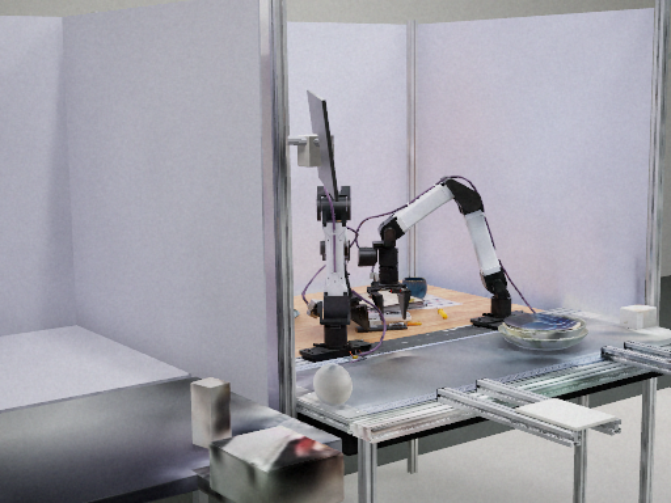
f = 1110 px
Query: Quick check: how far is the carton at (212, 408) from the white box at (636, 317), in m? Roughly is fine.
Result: ~1.5 meters
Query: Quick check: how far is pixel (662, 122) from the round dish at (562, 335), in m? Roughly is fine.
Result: ~0.7 meters
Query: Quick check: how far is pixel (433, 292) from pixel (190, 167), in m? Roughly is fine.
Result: ~1.4 meters
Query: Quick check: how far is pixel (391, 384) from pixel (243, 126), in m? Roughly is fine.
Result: ~0.7 meters
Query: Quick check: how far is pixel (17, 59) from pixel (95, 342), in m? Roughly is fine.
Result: ~0.8 meters
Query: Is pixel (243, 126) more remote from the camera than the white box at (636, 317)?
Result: no
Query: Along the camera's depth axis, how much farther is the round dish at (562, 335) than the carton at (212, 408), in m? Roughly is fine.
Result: ~0.7 meters
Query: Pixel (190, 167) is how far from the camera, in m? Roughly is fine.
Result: ~2.7 meters
